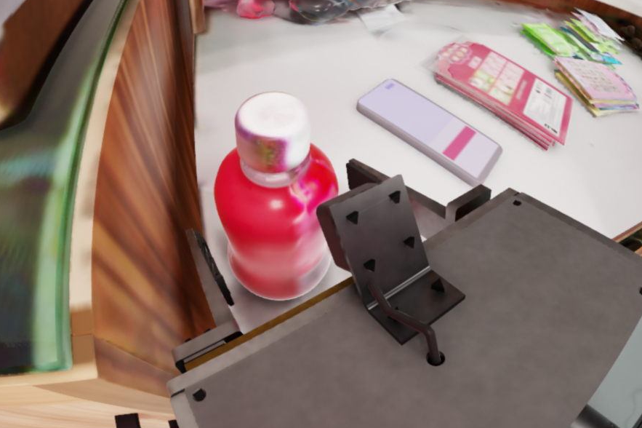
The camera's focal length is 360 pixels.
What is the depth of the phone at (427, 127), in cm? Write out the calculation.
Actual span: about 15.5 cm
Edges: (371, 90), (492, 169)
Apparent span = sqrt((492 - 371)^2 + (169 - 90)^2) = 145 px
Distance = focal length * actual span / apparent span = 360 * 15.5 / 145 = 38.5 cm
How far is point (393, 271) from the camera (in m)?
0.115
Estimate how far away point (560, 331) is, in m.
0.096
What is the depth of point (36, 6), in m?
0.109
